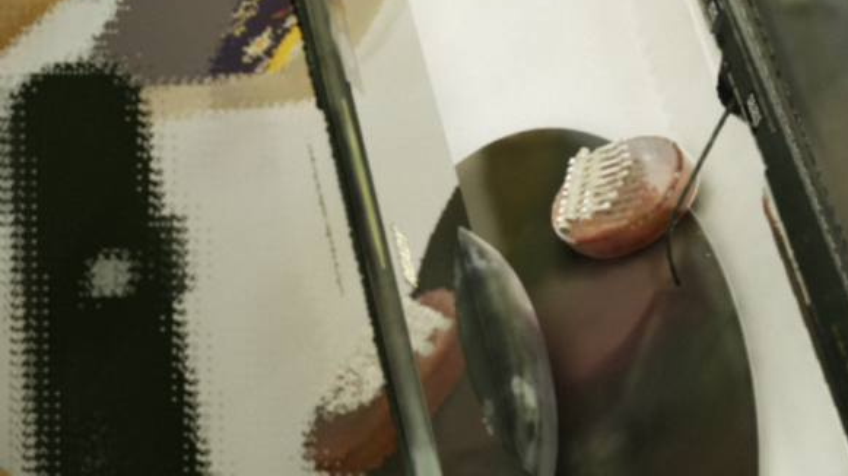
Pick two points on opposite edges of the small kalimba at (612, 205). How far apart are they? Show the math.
Real size ≈ 6.0 cm
Edges: (590, 255), (645, 134)
Size in pixels = √((645 - 590)² + (255 - 134)²) = 133 px
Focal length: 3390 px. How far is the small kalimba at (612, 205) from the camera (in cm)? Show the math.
Depth = focal length × real size / size in pixels = 3390 × 6.0 / 133 = 152.9 cm
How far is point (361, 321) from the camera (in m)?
1.341
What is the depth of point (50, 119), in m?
1.212
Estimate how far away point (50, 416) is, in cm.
104.9
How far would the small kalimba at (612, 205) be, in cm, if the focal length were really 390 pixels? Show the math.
Depth = focal length × real size / size in pixels = 390 × 6.0 / 133 = 17.6 cm
